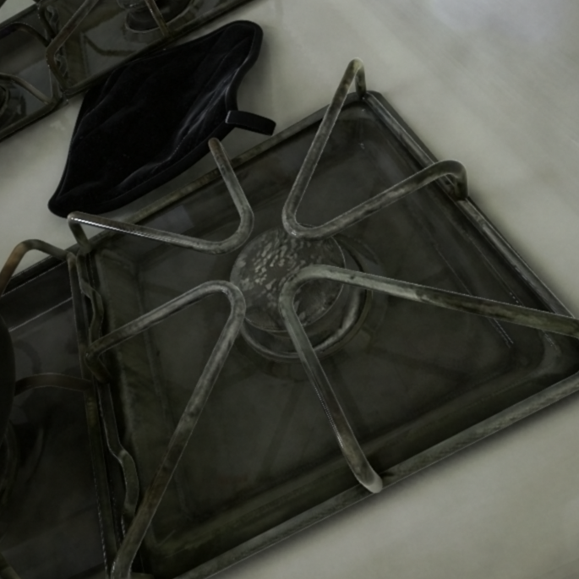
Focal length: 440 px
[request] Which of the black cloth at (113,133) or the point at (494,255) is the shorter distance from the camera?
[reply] the point at (494,255)
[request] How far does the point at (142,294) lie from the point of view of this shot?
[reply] approx. 11.7 inches
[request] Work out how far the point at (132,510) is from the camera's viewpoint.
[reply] approx. 8.2 inches
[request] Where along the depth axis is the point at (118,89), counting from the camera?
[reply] approx. 14.6 inches
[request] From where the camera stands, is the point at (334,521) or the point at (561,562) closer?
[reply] the point at (561,562)
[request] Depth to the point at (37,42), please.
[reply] approx. 20.6 inches
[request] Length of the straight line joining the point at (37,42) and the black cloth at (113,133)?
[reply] approx. 11.7 inches
